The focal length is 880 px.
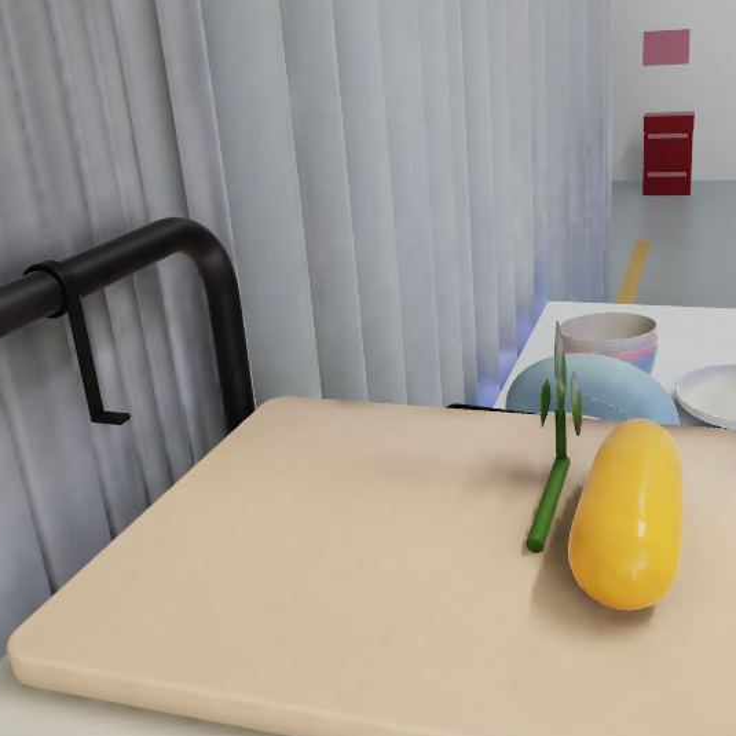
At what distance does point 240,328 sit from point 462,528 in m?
0.206

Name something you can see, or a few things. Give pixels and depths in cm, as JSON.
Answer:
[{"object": "beige bowl", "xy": [601, 326], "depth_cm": 132.2}, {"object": "green stem", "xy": [550, 494], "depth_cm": 39.2}, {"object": "yellow produce", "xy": [640, 522], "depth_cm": 31.2}]

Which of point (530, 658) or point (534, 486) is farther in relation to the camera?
point (534, 486)

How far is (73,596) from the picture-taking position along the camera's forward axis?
0.368m

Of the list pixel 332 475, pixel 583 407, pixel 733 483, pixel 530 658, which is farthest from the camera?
pixel 583 407

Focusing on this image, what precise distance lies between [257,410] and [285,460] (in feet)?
0.219

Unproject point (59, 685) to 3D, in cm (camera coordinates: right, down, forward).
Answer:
(-11.3, 11.7, 33.7)

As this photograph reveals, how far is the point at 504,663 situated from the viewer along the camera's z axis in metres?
0.308

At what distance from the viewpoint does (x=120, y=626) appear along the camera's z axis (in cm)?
34.7

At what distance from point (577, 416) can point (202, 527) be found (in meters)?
0.177

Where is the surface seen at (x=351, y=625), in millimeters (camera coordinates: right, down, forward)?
(-6, 96, 335)

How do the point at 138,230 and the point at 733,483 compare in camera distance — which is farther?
the point at 138,230

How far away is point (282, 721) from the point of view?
0.305 meters

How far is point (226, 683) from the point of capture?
1.027ft

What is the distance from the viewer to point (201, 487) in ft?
1.445

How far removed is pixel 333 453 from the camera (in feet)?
1.515

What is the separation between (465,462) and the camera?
440 millimetres

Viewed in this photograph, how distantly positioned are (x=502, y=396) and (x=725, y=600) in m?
0.986
